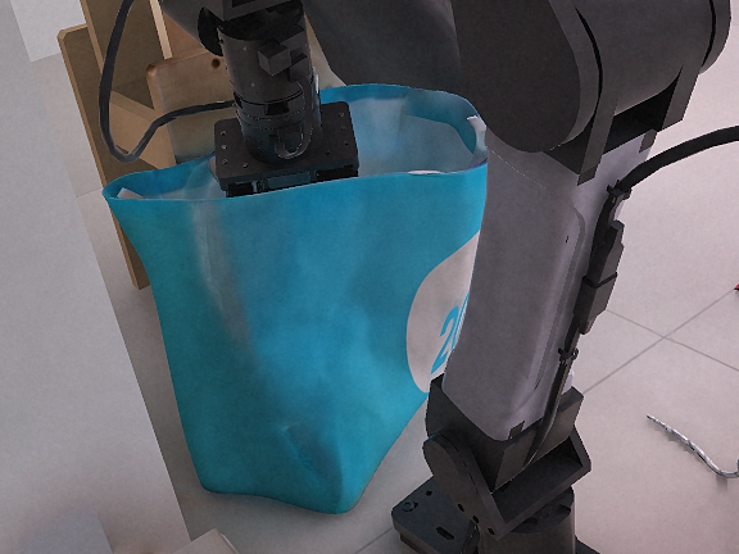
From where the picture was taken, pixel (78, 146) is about 142.8 cm away.
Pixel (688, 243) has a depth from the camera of 93.9 cm.
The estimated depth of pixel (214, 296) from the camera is 62.1 cm.
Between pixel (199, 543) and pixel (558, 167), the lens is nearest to pixel (558, 167).
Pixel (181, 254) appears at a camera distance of 62.9 cm.
